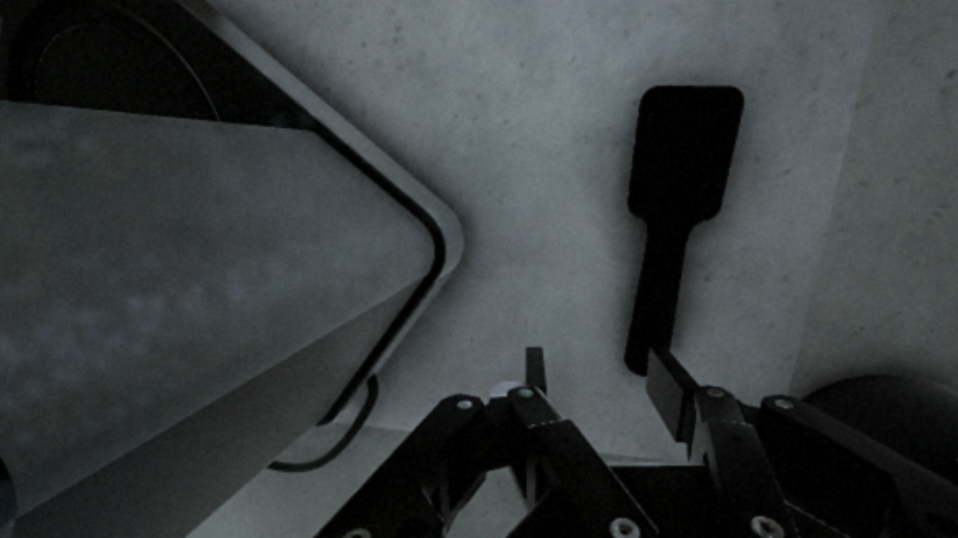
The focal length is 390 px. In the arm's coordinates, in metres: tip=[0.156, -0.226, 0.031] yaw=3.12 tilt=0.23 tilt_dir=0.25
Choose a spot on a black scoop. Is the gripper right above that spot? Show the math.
Black scoop: at (677, 115)
Going straight down, the gripper lands at: (599, 311)
Offset right in the picture ≈ 0.027 m
Offset up in the picture ≈ 0.105 m
Picture right, in the arm's axes = (cos(yaw), sin(yaw)) = (cos(3.12), sin(3.12)) = (-1.000, 0.022)
Picture up, in the arm's axes = (-sin(yaw), cos(yaw)) = (-0.022, -1.000)
Move = offset right × picture right + offset up × picture up = 0.027 × (-1.000, 0.022) + 0.105 × (-0.022, -1.000) = (-0.029, -0.104) m
Target = tip + move = (0.156, -0.226) + (-0.029, -0.104) = (0.127, -0.330) m
Length of the move = √((-0.029)² + (-0.104)²) = 0.108 m
Lined up (within 0.02 m)? 0.108 ≥ 0.02, so no
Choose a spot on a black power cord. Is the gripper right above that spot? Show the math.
Black power cord: at (364, 417)
Going straight down, the gripper lands at: (599, 311)
Offset right in the picture ≈ -0.150 m
Offset up in the picture ≈ -0.082 m
Picture right, in the arm's axes = (cos(yaw), sin(yaw)) = (cos(3.12), sin(3.12)) = (-1.000, 0.022)
Picture up, in the arm's axes = (-sin(yaw), cos(yaw)) = (-0.022, -1.000)
Move = offset right × picture right + offset up × picture up = -0.150 × (-1.000, 0.022) + (-0.082) × (-0.022, -1.000) = (0.152, 0.079) m
Target = tip + move = (0.156, -0.226) + (0.152, 0.079) = (0.308, -0.147) m
Length of the move = √(0.152² + 0.079²) = 0.171 m
Lined up (within 0.02 m)? 0.171 ≥ 0.02, so no
